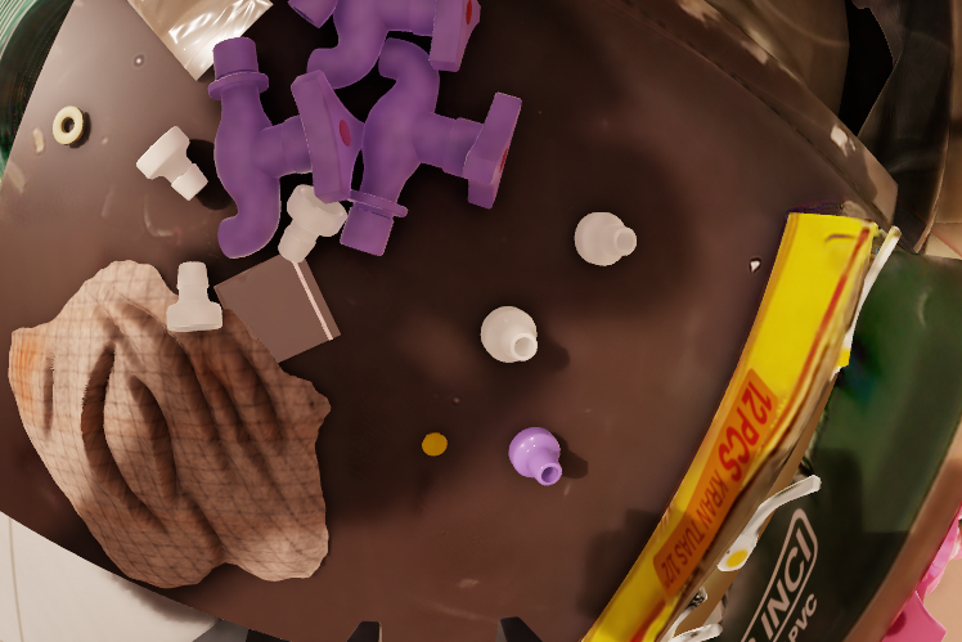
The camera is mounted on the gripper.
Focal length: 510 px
Question: is the clear zip bag at 272,304 thinner than 1.6 centimetres across
True or false?
Answer: False

Question: Please give distance of the purple tap at 327,155 from the white nozzle at 187,308. I need it in centimetres. Round it. Spell it out.
Answer: Nine centimetres

